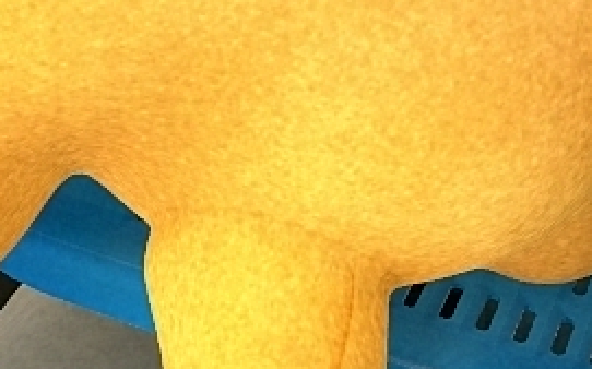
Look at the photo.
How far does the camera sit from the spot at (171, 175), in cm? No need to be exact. Roughly 21 cm.
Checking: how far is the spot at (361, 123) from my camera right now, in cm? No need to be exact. The spot at (361, 123) sits about 20 cm away.
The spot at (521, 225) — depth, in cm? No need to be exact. 22 cm, roughly.
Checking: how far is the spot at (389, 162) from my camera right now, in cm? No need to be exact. The depth is 20 cm.
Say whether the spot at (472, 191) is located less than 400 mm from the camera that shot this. Yes
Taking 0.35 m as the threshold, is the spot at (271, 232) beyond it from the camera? No
